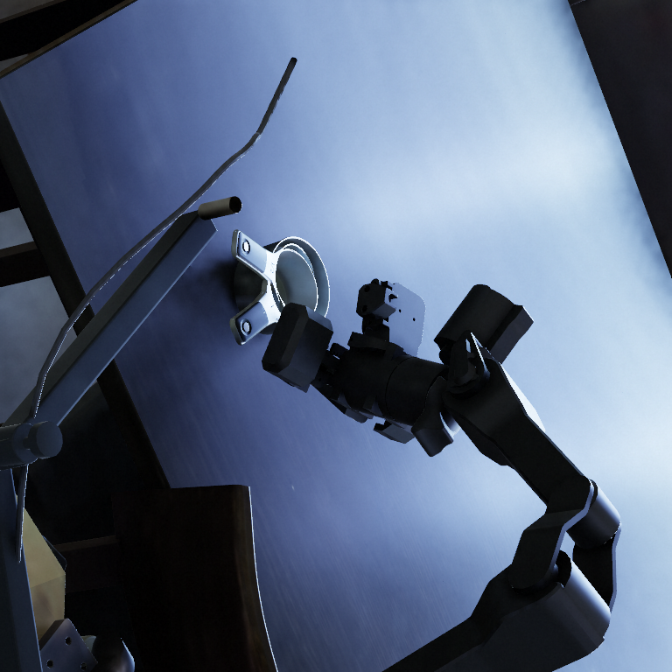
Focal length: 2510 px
Along the optical axis, the spot at <504, 173> is offset behind the medium silver measuring cup @ <262, 262> by 0.43 m.
From the lens, the spot at <298, 325> is about 2.09 m away.
The z-distance from the camera to the spot at <419, 29> is 2.55 m.
For the spot at <384, 425> versus the spot at <623, 410>, closer to the camera is the spot at <384, 425>.
